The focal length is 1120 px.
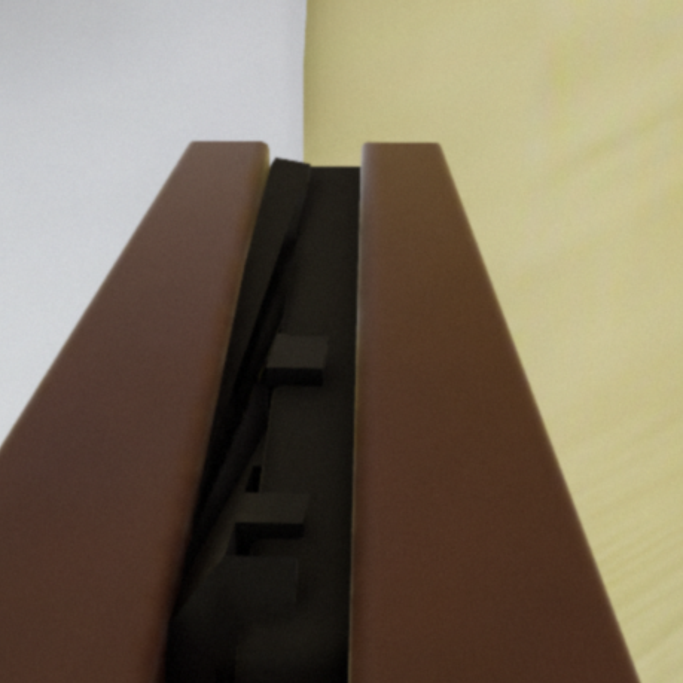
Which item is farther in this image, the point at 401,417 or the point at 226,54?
the point at 226,54

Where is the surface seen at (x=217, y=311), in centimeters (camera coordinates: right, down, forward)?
(-0.5, -0.1, 4.4)

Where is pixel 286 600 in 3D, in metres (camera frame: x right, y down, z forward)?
(-0.001, 0.007, 0.031)

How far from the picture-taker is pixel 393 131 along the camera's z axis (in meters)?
0.149

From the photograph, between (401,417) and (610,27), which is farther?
(610,27)

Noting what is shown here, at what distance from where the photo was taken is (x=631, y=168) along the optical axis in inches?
6.90

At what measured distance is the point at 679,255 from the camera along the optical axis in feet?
0.632

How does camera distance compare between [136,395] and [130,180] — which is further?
[130,180]

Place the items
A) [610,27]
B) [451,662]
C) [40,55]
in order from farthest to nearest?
[610,27], [40,55], [451,662]

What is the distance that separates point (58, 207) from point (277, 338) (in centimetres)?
8.9

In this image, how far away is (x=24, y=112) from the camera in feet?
0.390

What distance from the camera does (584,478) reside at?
0.706 feet

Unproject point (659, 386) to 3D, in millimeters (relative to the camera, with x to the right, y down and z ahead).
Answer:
(60, 8, 211)

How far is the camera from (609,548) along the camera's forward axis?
234 millimetres

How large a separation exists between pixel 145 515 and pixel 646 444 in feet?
0.651

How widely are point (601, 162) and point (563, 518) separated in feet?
0.480

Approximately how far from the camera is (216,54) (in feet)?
0.413

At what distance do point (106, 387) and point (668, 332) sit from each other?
0.178 m

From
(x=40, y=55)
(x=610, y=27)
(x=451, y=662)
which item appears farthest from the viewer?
(x=610, y=27)

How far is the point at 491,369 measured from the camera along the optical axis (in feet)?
0.130

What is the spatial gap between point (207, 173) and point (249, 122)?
0.079 meters

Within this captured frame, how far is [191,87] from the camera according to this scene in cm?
12.6

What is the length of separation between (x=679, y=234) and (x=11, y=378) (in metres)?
0.113
